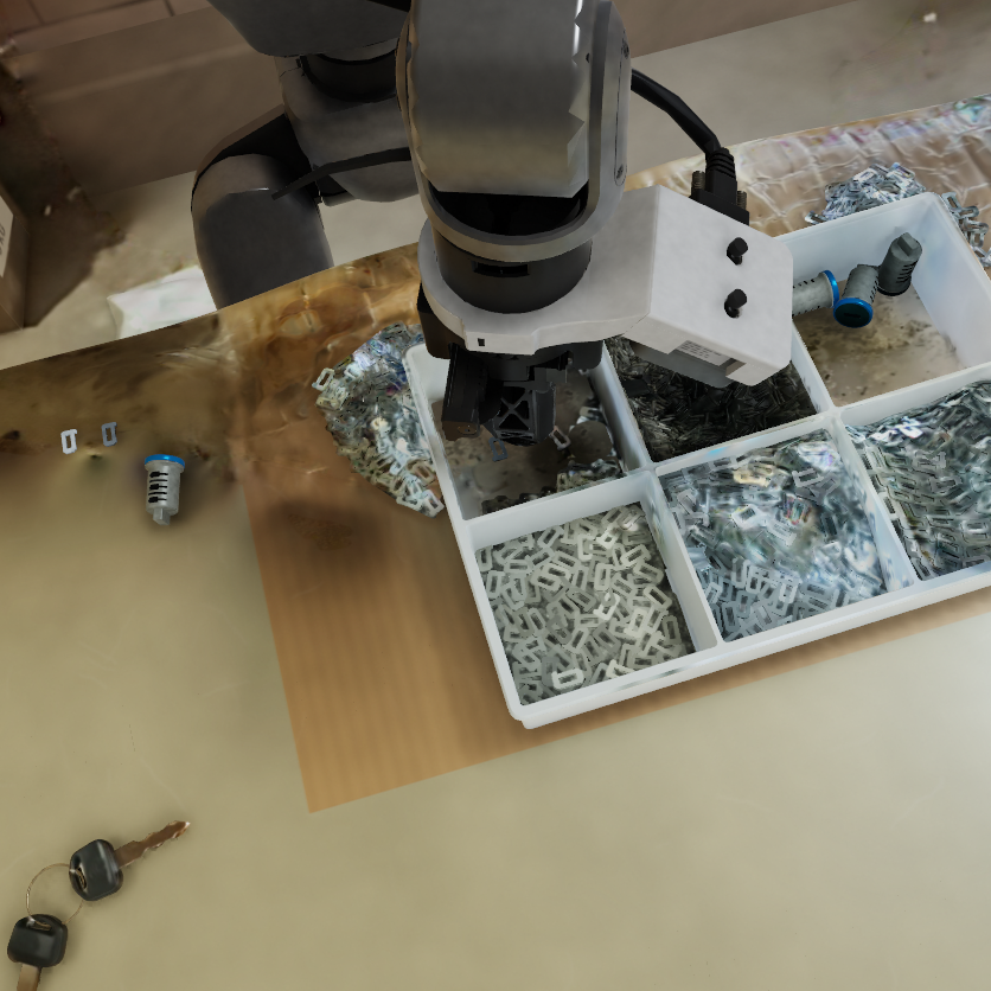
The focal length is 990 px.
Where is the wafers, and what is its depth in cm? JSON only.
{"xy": [568, 596], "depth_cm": 39.3}
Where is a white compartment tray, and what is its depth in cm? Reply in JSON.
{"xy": [918, 362], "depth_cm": 43.6}
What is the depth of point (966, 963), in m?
0.352
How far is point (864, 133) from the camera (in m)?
0.485
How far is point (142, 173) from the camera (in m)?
1.759
